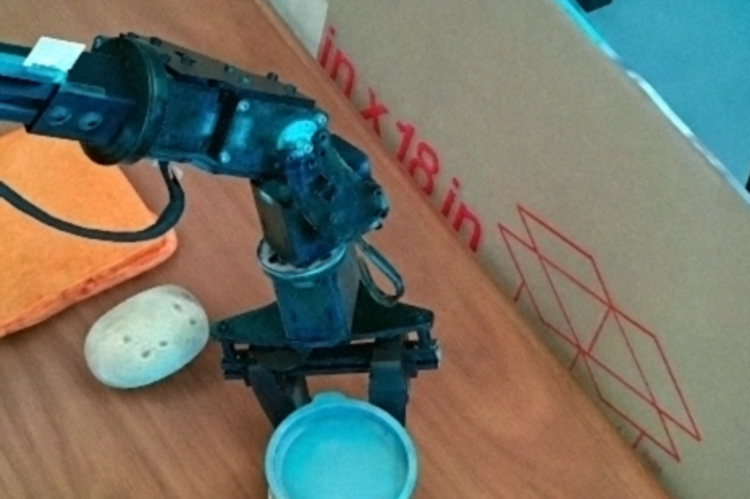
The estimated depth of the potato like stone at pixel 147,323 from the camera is eight hundred fifty-eight millimetres.
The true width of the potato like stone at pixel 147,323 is forty millimetres.
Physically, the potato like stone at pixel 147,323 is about fifty-nine millimetres in length.
